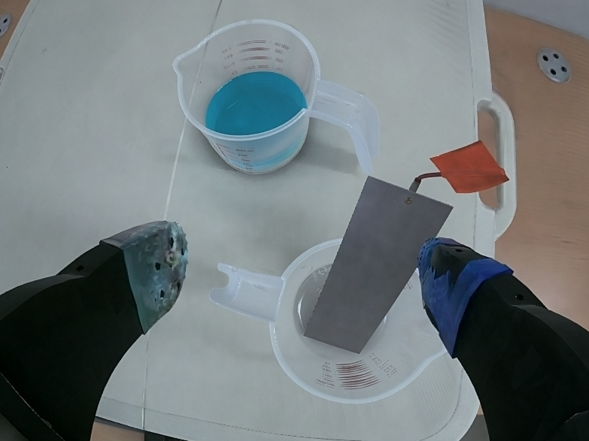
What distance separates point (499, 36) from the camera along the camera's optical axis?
1.872 ft

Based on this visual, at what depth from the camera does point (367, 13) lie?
33.1 centimetres

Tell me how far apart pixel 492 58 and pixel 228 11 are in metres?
0.470

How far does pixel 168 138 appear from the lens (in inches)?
12.29

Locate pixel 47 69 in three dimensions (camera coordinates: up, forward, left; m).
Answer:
(0.155, 0.332, 0.265)

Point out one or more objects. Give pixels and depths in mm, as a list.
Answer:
- metal plate [365,279]: 220 mm
- beaker [249,111]: 282 mm

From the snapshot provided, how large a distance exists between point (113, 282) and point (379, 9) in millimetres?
351

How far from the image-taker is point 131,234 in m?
0.096

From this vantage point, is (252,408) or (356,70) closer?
(252,408)

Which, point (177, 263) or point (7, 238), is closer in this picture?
point (177, 263)

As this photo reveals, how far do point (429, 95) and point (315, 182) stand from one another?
13.0 centimetres

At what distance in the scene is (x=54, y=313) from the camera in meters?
0.071

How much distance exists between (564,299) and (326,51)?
50.5 centimetres

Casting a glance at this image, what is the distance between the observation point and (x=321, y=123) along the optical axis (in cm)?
31.1

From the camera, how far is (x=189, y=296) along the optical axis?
0.948 ft

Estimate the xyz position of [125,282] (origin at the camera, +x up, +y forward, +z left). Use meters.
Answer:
(-0.016, 0.094, 0.044)

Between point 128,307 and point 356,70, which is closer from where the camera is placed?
point 128,307

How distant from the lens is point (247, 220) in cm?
29.8
